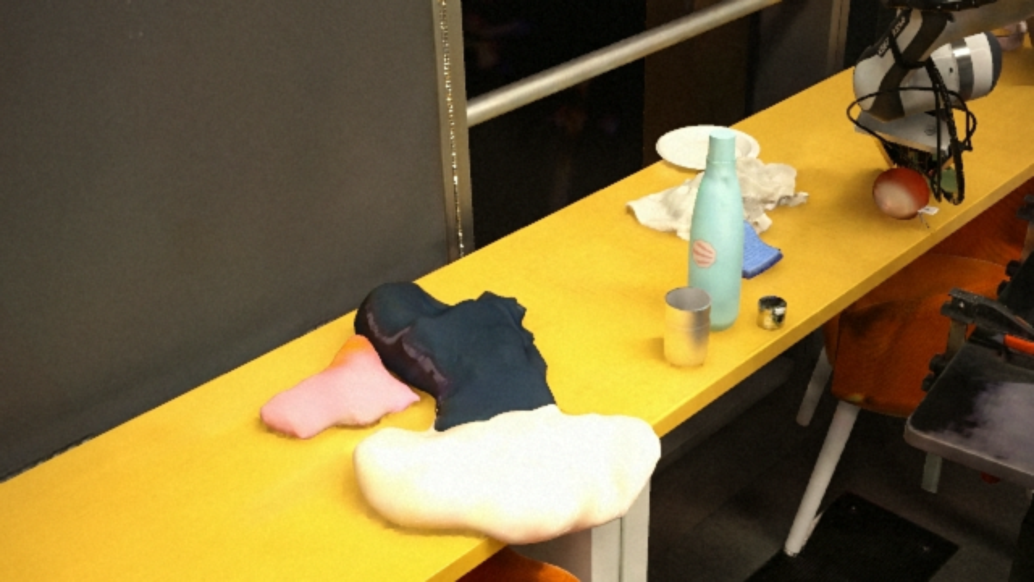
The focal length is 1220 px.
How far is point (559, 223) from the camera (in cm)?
183.5
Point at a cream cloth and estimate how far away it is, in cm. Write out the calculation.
Pixel: (538, 479)
Edge pixels: (365, 498), (660, 457)
Apparent size = sqrt((660 - 365)**2 + (498 - 457)**2) = 298 px
Real size ~ 33.0 cm
Distance from the camera = focal length * real size / apparent size = 1220 * 33.0 / 298 = 135.1 cm
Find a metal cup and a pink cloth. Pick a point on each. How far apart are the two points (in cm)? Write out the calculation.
Metal cup: pixel (689, 338), depth ~ 146.8 cm
Pink cloth: pixel (317, 400), depth ~ 141.3 cm
Offset in the image plane ~ 44.5 cm
Depth offset = 146.8 - 141.3 = 5.5 cm
Straight-line distance = sqrt(offset in the image plane**2 + depth offset**2) = sqrt(44.5**2 + 5.5**2) = 44.8 cm
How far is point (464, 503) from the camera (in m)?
1.232
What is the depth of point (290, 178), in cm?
154.8
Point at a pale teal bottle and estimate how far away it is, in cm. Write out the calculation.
Pixel: (719, 198)
Edge pixels: (690, 228), (744, 231)
Apparent size = sqrt((744 - 690)**2 + (231 - 228)**2) = 54 px
Real size ~ 6.6 cm
Distance from the camera = focal length * real size / apparent size = 1220 * 6.6 / 54 = 149.1 cm
